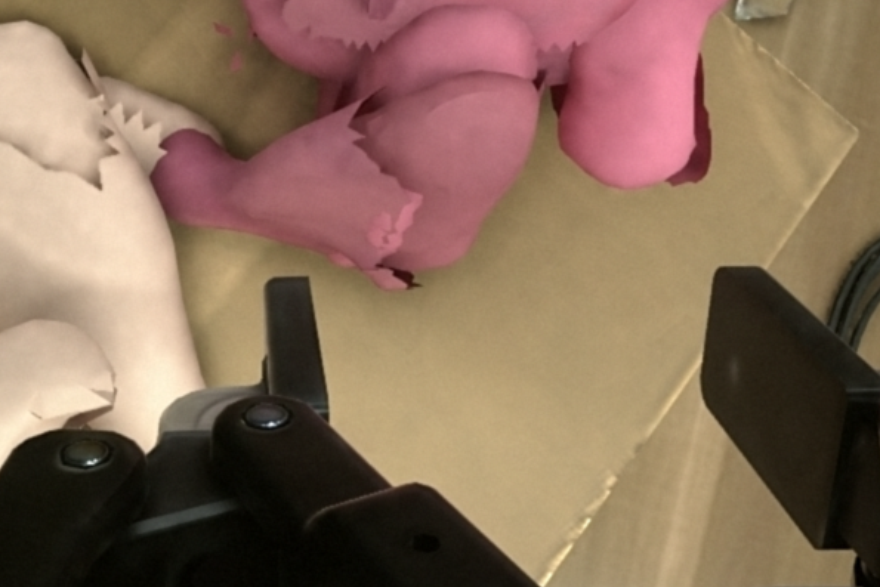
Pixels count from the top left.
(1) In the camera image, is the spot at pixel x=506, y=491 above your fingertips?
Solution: Nope
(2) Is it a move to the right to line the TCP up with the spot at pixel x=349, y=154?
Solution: Nope
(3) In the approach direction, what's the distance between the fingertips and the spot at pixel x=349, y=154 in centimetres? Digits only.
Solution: 11.4
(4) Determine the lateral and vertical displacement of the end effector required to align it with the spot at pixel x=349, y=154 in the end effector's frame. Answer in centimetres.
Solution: 1.3 to the left / 1.0 down
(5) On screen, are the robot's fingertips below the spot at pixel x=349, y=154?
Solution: Yep
